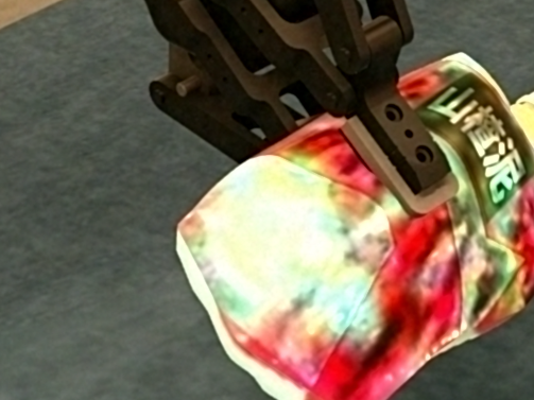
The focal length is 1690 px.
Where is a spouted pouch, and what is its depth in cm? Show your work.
Position in the image: (348, 261)
Endpoints: (306, 124), (462, 342)
Span in the image = sqrt((462 - 306)^2 + (342 - 124)^2) = 268 px
Actual span ≈ 8.4 cm
Depth = focal length * actual span / span in the image = 1690 * 8.4 / 268 = 53.0 cm
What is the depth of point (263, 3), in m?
0.52
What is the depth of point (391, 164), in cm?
51.8
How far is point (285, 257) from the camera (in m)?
0.51
